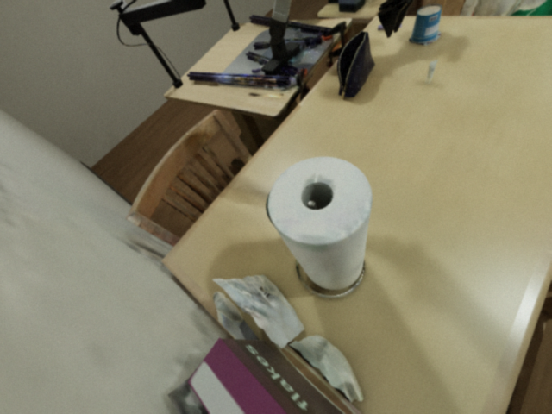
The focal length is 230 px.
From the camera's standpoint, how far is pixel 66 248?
1.333 feet

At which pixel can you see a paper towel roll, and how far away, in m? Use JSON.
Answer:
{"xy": [334, 262], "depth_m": 0.330}

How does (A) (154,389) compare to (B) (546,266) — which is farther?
(B) (546,266)

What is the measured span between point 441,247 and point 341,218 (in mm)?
352

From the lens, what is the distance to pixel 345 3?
1.69 m

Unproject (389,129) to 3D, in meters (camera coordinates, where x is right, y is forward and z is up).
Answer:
(0.336, 0.680, 0.228)

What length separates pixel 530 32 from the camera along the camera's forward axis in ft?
2.34

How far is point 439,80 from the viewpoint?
0.72 m

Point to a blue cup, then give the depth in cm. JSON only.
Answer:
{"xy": [430, 26], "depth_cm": 78.1}

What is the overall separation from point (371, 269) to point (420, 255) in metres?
0.11

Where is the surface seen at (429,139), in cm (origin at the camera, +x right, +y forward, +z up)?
(41.9, 62.6, 18.4)

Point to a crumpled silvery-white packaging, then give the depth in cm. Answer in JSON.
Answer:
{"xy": [342, 379], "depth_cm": 34.9}

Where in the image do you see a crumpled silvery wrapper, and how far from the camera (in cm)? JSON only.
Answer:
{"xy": [274, 304], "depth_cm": 45.1}

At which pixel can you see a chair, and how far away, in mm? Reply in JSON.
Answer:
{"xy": [141, 209], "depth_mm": 687}

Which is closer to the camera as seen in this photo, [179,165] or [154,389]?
[154,389]

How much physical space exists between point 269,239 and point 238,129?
1743 millimetres

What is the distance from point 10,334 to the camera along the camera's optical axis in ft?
0.64

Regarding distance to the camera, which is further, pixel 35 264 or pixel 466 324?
pixel 466 324

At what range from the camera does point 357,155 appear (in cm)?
66.7

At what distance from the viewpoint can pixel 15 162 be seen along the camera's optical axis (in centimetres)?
70.2

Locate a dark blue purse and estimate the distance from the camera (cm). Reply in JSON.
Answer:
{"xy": [357, 72], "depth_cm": 73.9}

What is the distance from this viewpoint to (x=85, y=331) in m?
0.26

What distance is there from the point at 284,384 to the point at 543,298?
486 mm
